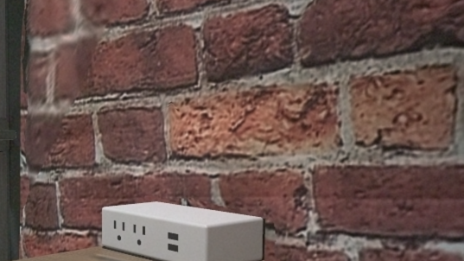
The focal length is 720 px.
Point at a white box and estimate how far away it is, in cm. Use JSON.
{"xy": [240, 244], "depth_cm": 60.5}
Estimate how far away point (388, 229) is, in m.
0.590
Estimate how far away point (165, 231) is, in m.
0.616
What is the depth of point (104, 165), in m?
0.783
